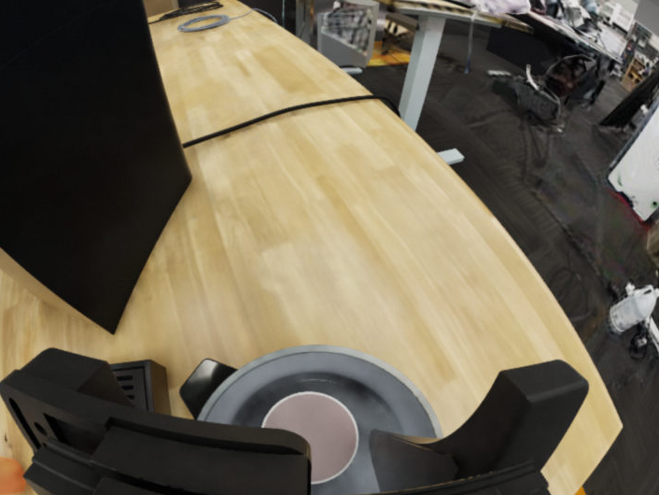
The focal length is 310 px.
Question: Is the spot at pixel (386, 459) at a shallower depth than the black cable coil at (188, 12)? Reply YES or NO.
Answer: YES.

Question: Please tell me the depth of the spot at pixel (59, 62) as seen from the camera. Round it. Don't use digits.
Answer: Nine centimetres.

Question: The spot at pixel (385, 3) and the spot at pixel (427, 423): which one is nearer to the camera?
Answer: The spot at pixel (427, 423).

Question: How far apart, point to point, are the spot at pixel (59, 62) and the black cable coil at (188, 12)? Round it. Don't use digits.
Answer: Ninety-five centimetres.

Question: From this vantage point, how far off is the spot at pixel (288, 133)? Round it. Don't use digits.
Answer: Thirty-four centimetres.

